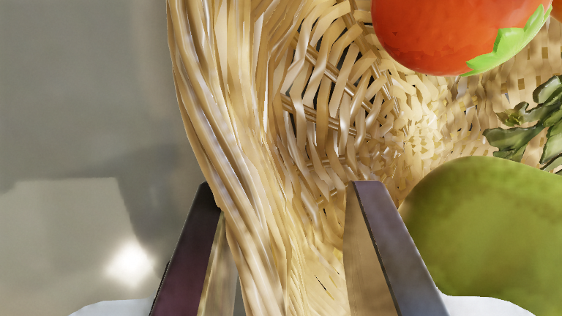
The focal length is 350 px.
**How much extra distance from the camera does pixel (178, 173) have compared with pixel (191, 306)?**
approx. 6.4 cm

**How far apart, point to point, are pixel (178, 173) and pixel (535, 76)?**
approx. 14.1 cm

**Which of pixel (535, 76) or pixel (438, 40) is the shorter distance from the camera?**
pixel (438, 40)

